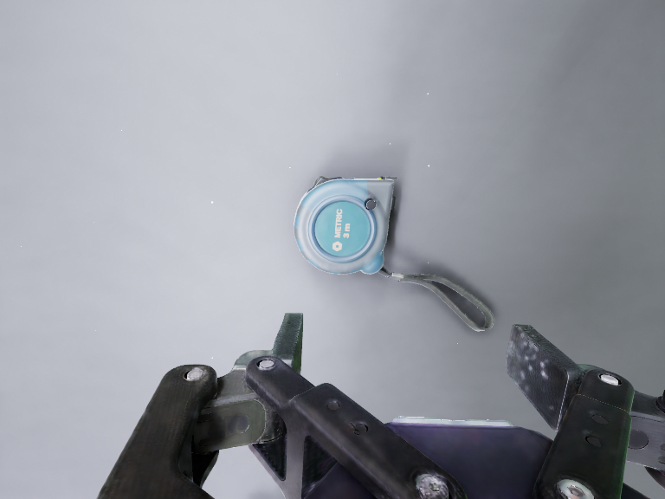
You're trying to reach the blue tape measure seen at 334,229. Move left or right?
left
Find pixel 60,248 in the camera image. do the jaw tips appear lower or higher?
lower
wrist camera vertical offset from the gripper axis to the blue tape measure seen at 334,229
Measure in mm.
up by 31mm
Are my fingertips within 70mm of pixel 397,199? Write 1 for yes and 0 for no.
0
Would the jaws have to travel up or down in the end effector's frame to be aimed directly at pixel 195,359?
down
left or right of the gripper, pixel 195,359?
left
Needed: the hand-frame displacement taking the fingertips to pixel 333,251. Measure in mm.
left by 29mm, up by 16mm and forward by 70mm
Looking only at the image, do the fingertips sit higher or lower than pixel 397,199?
lower
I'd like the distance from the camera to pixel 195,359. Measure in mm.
285mm
